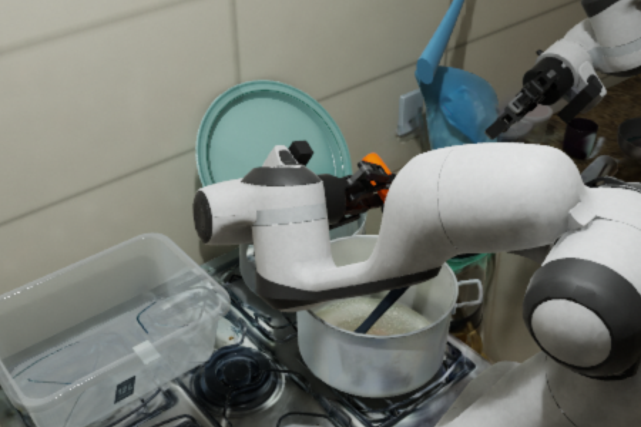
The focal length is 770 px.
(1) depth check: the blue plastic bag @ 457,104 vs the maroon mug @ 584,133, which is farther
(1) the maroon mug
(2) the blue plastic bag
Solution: (1) the maroon mug
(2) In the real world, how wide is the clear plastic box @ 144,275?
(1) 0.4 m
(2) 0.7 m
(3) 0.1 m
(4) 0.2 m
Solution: (1) 0.4 m
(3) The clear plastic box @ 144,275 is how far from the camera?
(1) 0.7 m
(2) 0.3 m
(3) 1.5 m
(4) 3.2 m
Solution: (3) 1.5 m
